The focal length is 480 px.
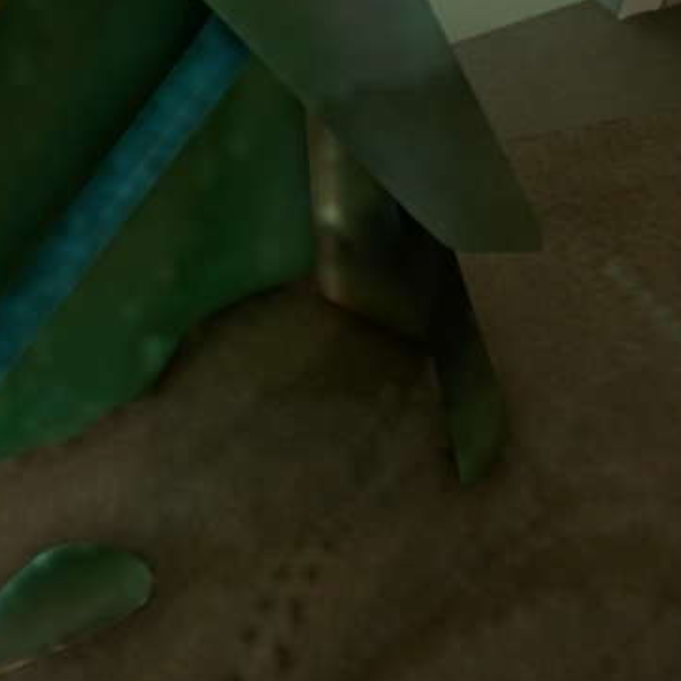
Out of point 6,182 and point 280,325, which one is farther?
point 280,325

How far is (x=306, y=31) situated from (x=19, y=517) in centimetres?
18.1

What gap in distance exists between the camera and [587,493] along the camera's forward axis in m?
0.147

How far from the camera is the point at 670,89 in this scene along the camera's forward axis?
4.045ft

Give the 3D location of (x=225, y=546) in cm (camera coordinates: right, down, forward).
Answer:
(-3.6, 6.2, 14.9)

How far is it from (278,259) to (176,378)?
59mm

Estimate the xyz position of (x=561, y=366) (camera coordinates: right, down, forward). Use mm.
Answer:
(73, 8, 167)

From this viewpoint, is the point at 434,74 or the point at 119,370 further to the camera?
the point at 119,370

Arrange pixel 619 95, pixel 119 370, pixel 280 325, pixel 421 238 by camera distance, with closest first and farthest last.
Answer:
pixel 421 238 < pixel 119 370 < pixel 280 325 < pixel 619 95

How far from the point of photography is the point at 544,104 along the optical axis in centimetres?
126.7

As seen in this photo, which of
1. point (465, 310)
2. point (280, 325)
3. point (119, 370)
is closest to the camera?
point (465, 310)

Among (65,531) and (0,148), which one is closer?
(0,148)

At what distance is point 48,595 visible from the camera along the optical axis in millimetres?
129

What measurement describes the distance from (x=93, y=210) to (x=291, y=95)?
6.4cm

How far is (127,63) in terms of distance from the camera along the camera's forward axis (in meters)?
0.058

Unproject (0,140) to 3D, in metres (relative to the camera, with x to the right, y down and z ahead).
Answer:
(-0.039, -0.023, 0.051)

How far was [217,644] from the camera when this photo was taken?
0.135 metres

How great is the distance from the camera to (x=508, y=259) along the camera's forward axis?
0.619 feet

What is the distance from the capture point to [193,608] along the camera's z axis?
14.2 cm

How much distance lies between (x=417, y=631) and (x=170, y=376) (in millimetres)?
115

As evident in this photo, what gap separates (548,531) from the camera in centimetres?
14.2

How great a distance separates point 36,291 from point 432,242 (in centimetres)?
6.5

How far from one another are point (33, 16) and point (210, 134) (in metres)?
0.054
